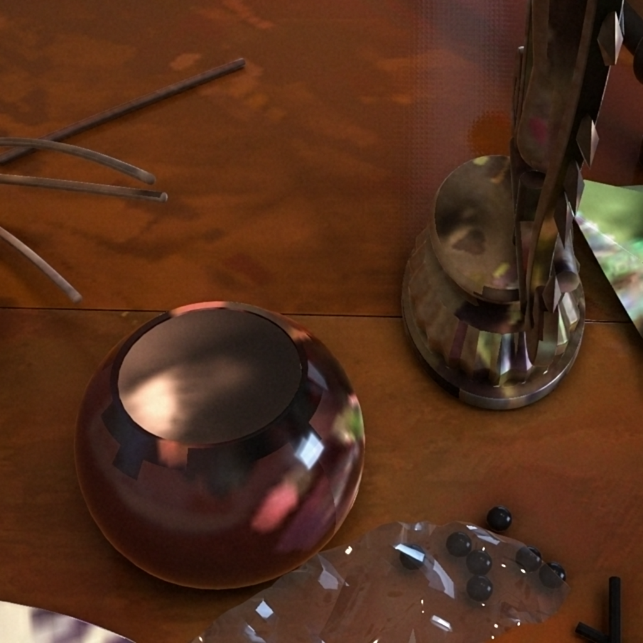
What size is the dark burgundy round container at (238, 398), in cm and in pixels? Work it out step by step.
Actual span ≈ 7.0 cm
Edges: (74, 445), (364, 445)
Span in pixels = 364 - 74 = 290 px
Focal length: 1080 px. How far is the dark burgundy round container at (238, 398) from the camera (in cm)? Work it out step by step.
Distance = focal length × actual span / span in pixels = 1080 × 7.0 / 290 = 26.1 cm
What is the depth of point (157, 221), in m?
0.38
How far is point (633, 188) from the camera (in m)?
0.36
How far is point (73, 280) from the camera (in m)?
0.36
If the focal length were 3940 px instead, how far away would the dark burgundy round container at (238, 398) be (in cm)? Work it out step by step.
Distance = focal length × actual span / span in pixels = 3940 × 7.0 / 290 = 95.1 cm
